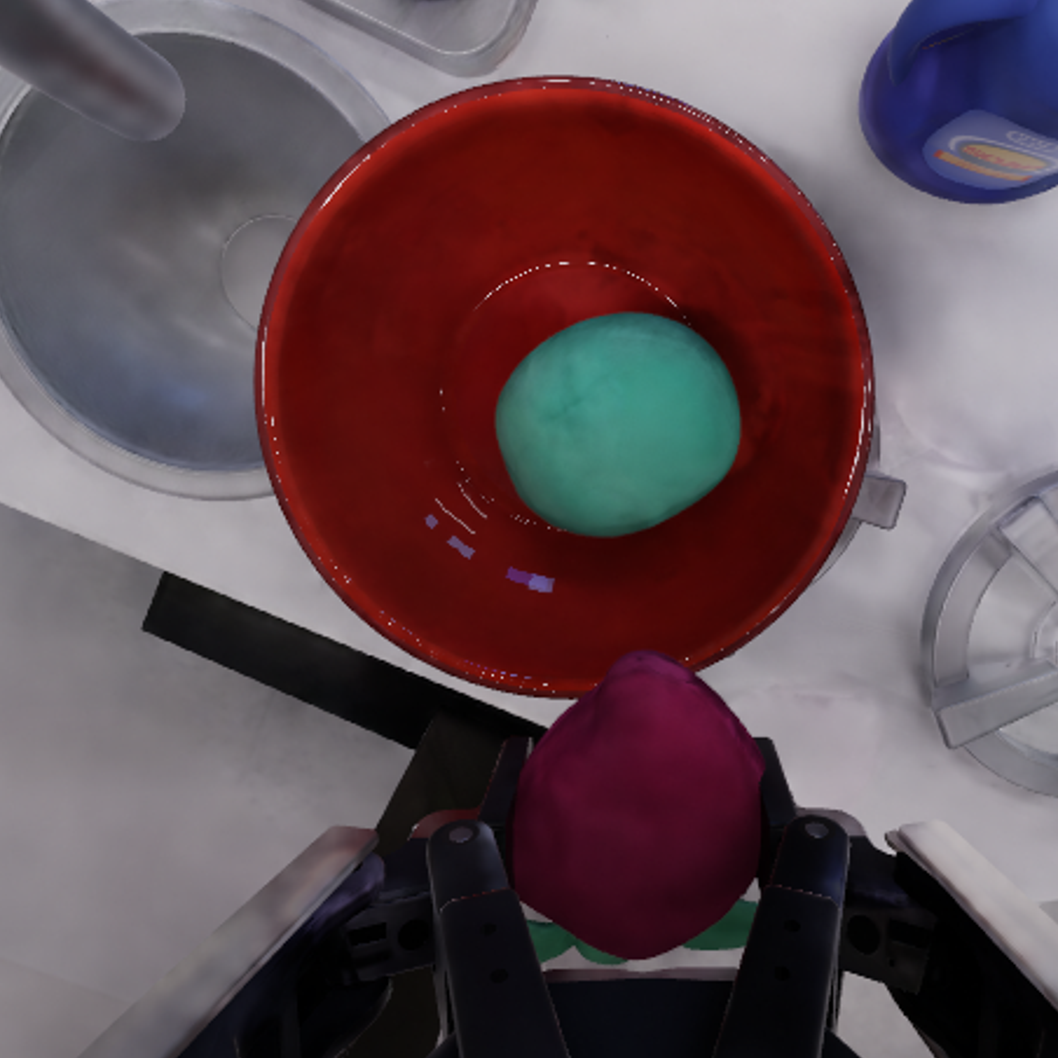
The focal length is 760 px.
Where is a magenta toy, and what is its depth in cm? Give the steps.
Pixel: (677, 860)
Opposite edges: (515, 801), (760, 816)
Size in the image = sqrt((760 - 515)**2 + (816 - 801)**2) = 245 px
Physical size ~ 5.0 cm
Distance = focal length * physical size / size in the image = 760 * 5.0 / 245 = 15.5 cm
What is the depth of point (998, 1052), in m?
0.111
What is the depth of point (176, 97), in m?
0.163
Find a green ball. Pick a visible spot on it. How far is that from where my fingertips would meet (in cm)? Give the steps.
Where the fingertips would meet: pixel (639, 772), depth ~ 18.7 cm
Green ball: pixel (609, 403), depth ~ 18.7 cm
Forward = object depth - fingertip depth = 18.7 - 18.7 = 0.0 cm
Right of the fingertips ~ -0.7 cm
Down from the fingertips ~ -8.9 cm
Total distance = sqrt(forward**2 + right**2 + down**2) = sqrt(0.0**2 + (-0.7)**2 + (-8.9)**2) = 8.9 cm
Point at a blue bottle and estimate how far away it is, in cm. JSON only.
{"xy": [977, 87], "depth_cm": 18.6}
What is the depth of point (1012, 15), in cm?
16.4
